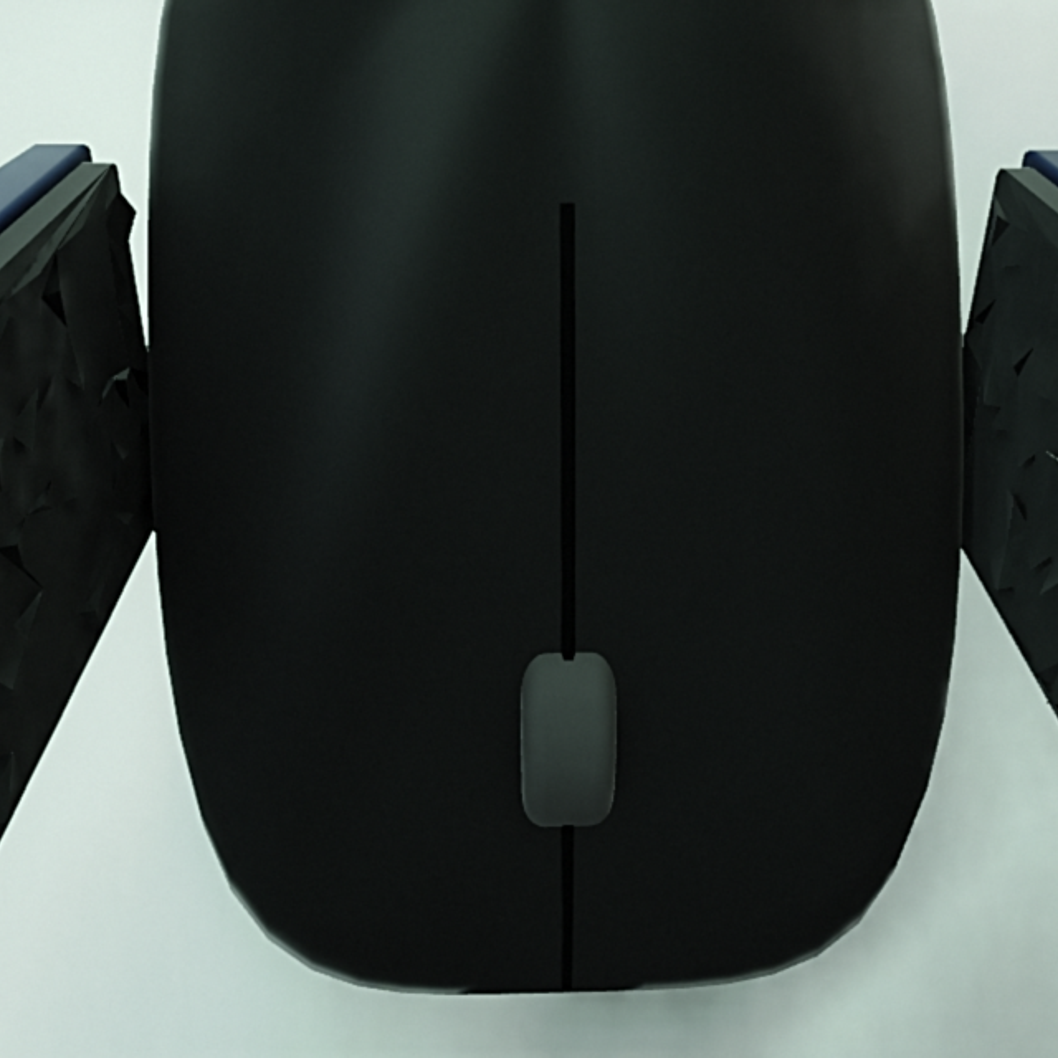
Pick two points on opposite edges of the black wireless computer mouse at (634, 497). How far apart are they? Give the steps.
Actual span ≈ 5.3 cm
Endpoints: (152, 497), (962, 497)
Span in the image = 962 - 152 = 810 px
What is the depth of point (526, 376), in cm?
7.3
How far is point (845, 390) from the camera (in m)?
0.076
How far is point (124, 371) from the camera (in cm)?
8.4
